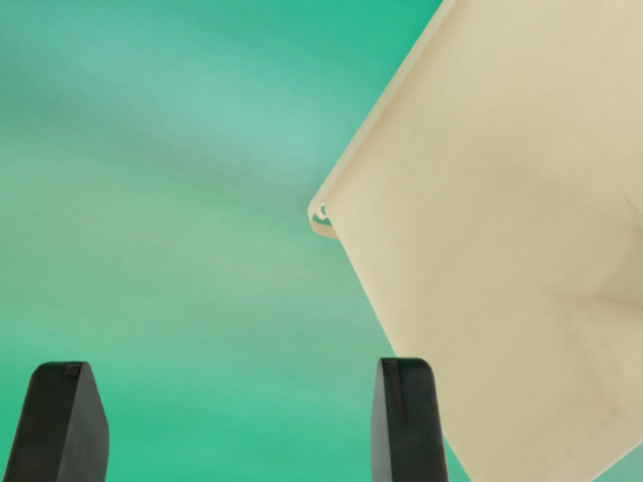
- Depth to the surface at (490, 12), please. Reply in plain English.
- Roughly 0.20 m from the viewpoint.
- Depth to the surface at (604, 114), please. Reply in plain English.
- Roughly 0.17 m from the viewpoint.
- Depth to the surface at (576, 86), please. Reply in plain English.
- Roughly 0.17 m from the viewpoint.
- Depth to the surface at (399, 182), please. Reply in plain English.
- Roughly 0.22 m from the viewpoint.
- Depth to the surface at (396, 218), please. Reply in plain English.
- Roughly 0.22 m from the viewpoint.
